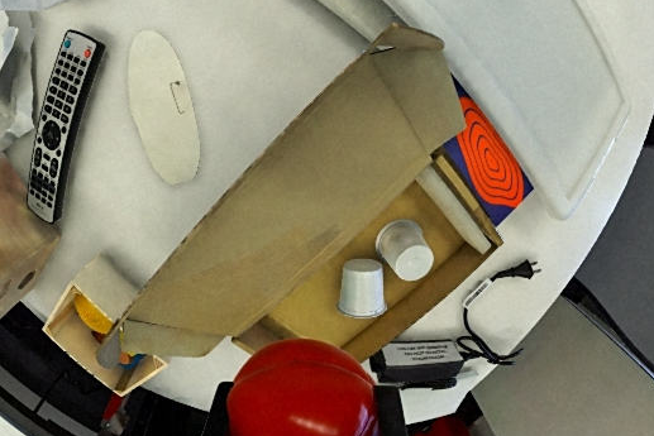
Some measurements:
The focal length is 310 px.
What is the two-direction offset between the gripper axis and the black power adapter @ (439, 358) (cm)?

right: 14.4 centimetres; down: 19.5 centimetres

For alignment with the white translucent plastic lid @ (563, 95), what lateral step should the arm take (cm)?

right: 23.9 centimetres

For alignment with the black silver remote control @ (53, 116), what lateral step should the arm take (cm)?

left: 26.0 centimetres

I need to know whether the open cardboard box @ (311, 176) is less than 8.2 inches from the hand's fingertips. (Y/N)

Y

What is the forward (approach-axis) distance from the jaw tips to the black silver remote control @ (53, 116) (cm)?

16.3 centimetres

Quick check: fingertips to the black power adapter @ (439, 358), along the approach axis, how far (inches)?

6.9 inches

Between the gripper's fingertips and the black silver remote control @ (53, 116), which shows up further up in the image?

the black silver remote control @ (53, 116)

